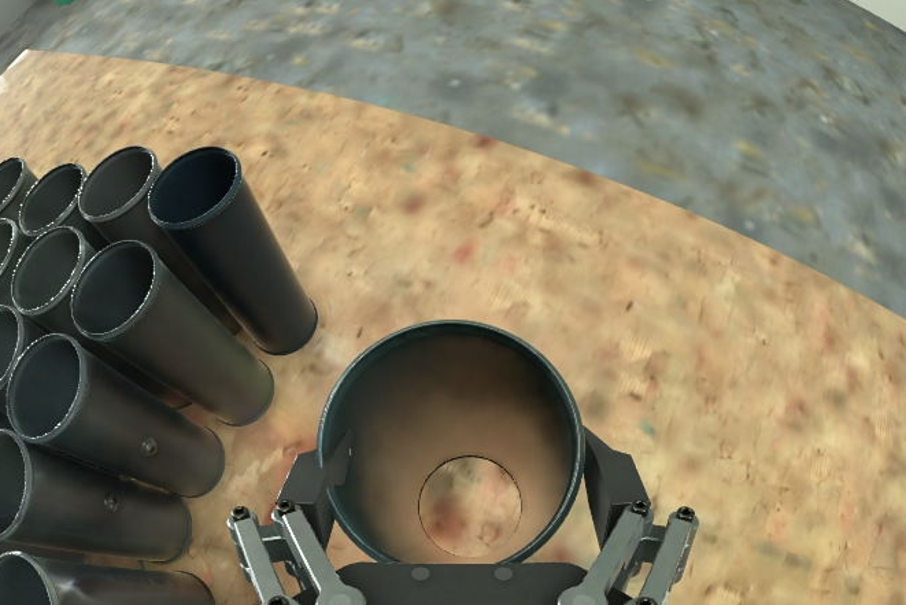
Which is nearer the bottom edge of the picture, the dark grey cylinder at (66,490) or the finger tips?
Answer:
the dark grey cylinder at (66,490)
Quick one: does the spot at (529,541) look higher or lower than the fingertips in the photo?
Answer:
lower
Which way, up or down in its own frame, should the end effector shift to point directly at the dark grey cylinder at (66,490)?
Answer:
down
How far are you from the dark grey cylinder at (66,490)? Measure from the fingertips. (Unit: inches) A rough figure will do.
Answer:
14 in
